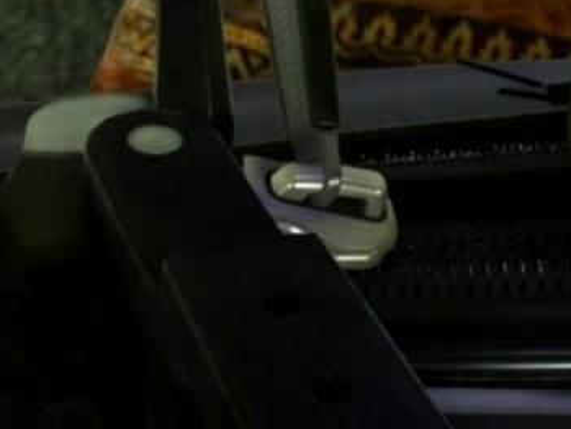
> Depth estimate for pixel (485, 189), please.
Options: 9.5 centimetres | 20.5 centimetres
20.5 centimetres
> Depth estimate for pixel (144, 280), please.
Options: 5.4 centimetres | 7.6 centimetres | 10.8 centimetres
10.8 centimetres
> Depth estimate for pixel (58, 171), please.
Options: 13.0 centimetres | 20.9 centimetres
13.0 centimetres
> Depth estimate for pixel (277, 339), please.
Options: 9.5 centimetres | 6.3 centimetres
9.5 centimetres
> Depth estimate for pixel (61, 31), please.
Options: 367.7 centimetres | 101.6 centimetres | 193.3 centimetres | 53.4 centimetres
53.4 centimetres
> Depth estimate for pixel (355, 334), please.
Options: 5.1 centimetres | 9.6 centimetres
9.6 centimetres
